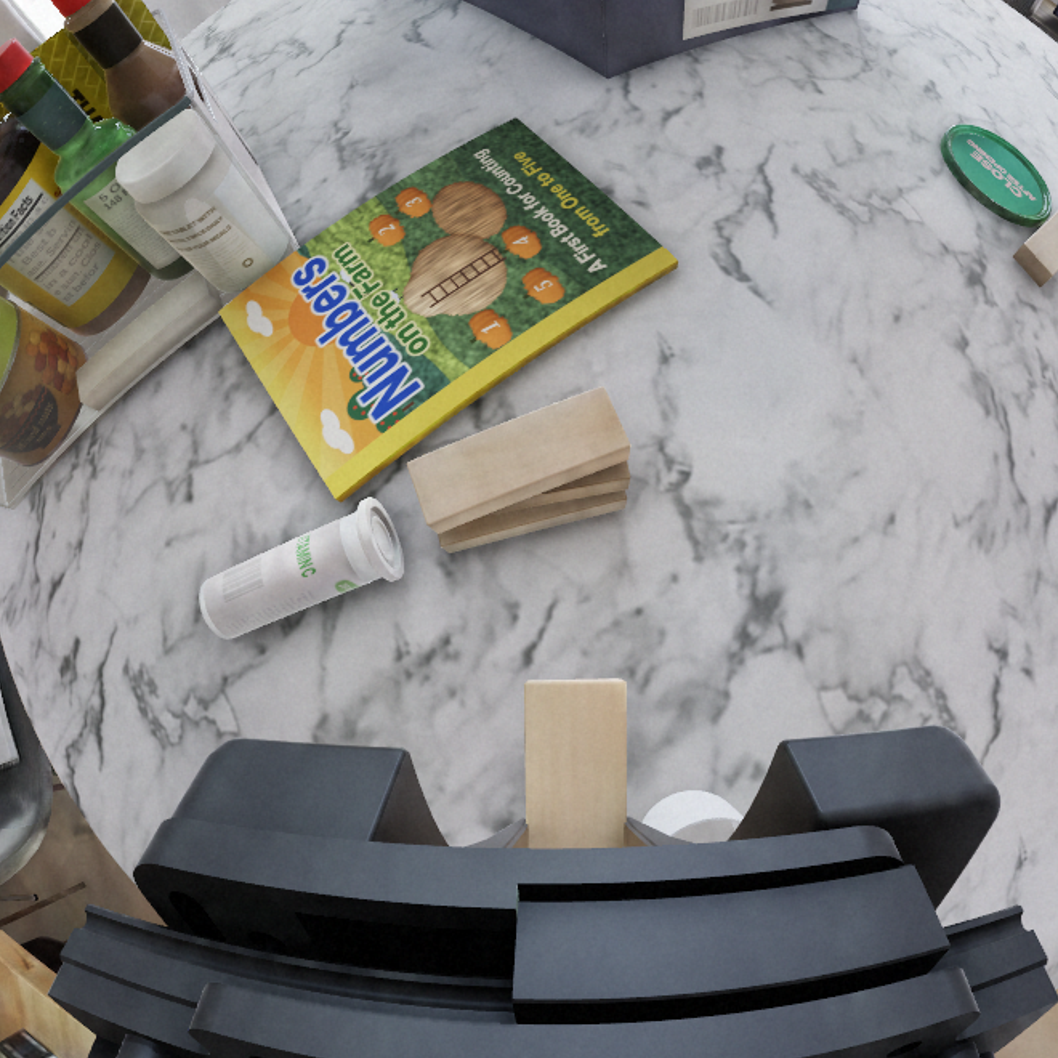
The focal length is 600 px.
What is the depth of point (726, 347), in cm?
24.8
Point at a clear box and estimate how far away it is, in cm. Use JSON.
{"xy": [21, 379], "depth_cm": 20.7}
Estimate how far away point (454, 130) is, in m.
0.277
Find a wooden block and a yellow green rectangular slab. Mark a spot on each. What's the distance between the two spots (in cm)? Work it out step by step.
Wooden block: pixel (568, 794), depth ~ 14.2 cm
Yellow green rectangular slab: pixel (399, 348), depth ~ 25.2 cm
Gap across the image ~ 17.3 cm
Depth gap = 25.2 - 14.2 = 11.0 cm
Straight-line distance = sqrt(gap across the image**2 + depth gap**2) = sqrt(17.3**2 + 11.0**2) = 20.5 cm
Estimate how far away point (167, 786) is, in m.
0.247
